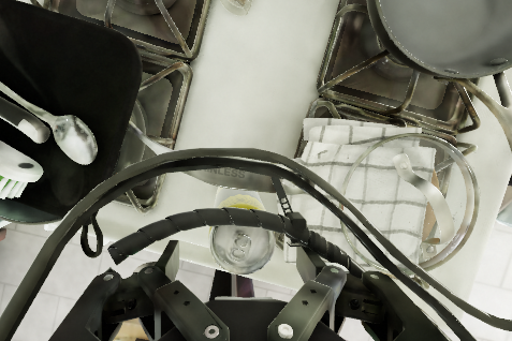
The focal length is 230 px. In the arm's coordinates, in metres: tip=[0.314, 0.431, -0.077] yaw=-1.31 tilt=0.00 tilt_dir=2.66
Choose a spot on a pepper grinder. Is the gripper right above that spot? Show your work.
Pepper grinder: at (236, 4)
Going straight down, the gripper lands at: (237, 240)
Gap right in the image ≈ 0.002 m
Gap up in the image ≈ 0.246 m
Image right, in the arm's axes = (cos(yaw), sin(yaw)) = (cos(-1.31), sin(-1.31)) = (0.258, -0.966)
Image up, in the arm's axes = (-sin(yaw), cos(yaw)) = (0.966, 0.258)
Move = gap right × image right + gap up × image up = 0.002 × (0.258, -0.966) + 0.246 × (0.966, 0.258) = (0.238, 0.062) m
Target = tip + move = (0.314, 0.431) + (0.238, 0.062) = (0.552, 0.493) m
Length of the move = √(0.238² + 0.062²) = 0.246 m
Lined up (within 0.02 m)? 0.246 ≥ 0.02, so no
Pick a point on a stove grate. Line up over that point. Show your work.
Stove grate: at (334, 112)
Going straight down, the gripper lands at: (237, 240)
Gap right in the image ≈ 0.123 m
Gap up in the image ≈ 0.113 m
Image right, in the arm's axes = (cos(yaw), sin(yaw)) = (cos(-1.31), sin(-1.31)) = (0.258, -0.966)
Image up, in the arm's axes = (-sin(yaw), cos(yaw)) = (0.966, 0.258)
Move = gap right × image right + gap up × image up = 0.123 × (0.258, -0.966) + 0.113 × (0.966, 0.258) = (0.141, -0.090) m
Target = tip + move = (0.314, 0.431) + (0.141, -0.090) = (0.455, 0.341) m
Length of the move = √(0.141² + (-0.090)²) = 0.167 m
Lined up already (within 0.02 m)? 0.167 ≥ 0.02, so no
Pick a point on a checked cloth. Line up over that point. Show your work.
Checked cloth: at (334, 135)
Going straight down, the gripper lands at: (237, 240)
Gap right in the image ≈ 0.113 m
Gap up in the image ≈ 0.084 m
Image right, in the arm's axes = (cos(yaw), sin(yaw)) = (cos(-1.31), sin(-1.31)) = (0.258, -0.966)
Image up, in the arm's axes = (-sin(yaw), cos(yaw)) = (0.966, 0.258)
Move = gap right × image right + gap up × image up = 0.113 × (0.258, -0.966) + 0.084 × (0.966, 0.258) = (0.110, -0.087) m
Target = tip + move = (0.314, 0.431) + (0.110, -0.087) = (0.424, 0.344) m
Length of the move = √(0.110² + (-0.087)²) = 0.140 m
Lined up already (within 0.02 m)? 0.140 ≥ 0.02, so no
